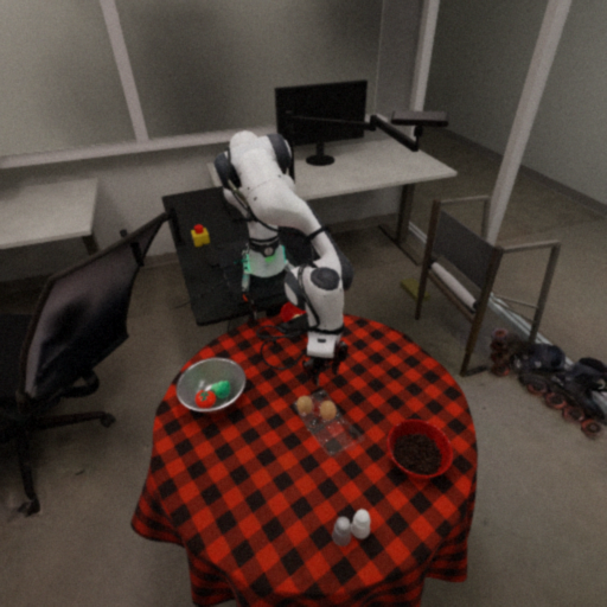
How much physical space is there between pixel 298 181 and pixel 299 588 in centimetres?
215.7

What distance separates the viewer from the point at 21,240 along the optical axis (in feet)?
6.654

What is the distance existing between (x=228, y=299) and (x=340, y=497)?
85.5 centimetres

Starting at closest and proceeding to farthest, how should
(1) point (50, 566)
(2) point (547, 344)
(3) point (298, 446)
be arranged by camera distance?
1. (3) point (298, 446)
2. (1) point (50, 566)
3. (2) point (547, 344)

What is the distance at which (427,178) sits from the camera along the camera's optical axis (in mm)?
2571

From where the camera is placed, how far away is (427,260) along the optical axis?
91.68 inches

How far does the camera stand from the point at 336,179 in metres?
2.552

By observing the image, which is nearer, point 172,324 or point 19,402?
point 19,402

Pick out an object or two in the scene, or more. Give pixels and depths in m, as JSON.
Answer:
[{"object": "silver bowl", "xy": [221, 366], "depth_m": 1.264}, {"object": "white container", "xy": [364, 530], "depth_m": 0.900}, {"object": "clear egg carton", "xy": [336, 439], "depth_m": 1.114}, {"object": "grey container", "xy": [343, 522], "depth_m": 0.880}, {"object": "red bowl", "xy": [417, 427], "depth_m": 1.103}]

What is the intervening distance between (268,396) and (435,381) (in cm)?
52.0

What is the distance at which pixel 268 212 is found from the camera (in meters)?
1.004

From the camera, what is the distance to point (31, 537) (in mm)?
1631

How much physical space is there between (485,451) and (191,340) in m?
1.705

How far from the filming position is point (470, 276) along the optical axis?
201.2 centimetres

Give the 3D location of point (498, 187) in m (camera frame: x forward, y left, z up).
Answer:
(2.390, -1.142, 0.677)

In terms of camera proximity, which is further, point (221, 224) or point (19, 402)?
point (221, 224)

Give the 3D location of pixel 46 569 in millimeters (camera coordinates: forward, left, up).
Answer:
(1542, 969, -1005)

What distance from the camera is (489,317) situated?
261.8cm
